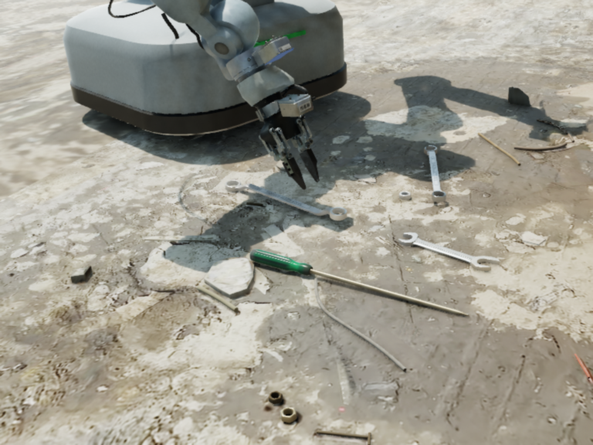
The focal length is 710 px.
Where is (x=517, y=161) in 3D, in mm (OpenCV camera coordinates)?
(442, -121, 1427)

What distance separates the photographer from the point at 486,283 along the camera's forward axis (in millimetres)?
1050

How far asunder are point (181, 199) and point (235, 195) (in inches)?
4.20

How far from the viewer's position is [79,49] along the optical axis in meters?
1.708

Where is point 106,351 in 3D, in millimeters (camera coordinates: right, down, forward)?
(-257, 173, 965)

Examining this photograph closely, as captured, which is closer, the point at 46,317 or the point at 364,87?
the point at 46,317

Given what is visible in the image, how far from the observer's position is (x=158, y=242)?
1.233 metres

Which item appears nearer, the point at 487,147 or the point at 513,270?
the point at 513,270

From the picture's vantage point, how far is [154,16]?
1642 mm

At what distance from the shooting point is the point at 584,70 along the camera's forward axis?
1974mm

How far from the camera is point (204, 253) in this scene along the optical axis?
3.897 feet

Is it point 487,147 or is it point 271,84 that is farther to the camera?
point 487,147

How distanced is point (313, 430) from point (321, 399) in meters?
0.053

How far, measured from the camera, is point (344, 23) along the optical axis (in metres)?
2.732

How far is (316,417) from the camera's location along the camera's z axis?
823mm

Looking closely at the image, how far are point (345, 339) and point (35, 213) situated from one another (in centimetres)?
72.7

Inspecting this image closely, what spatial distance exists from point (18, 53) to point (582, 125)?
2.008 meters
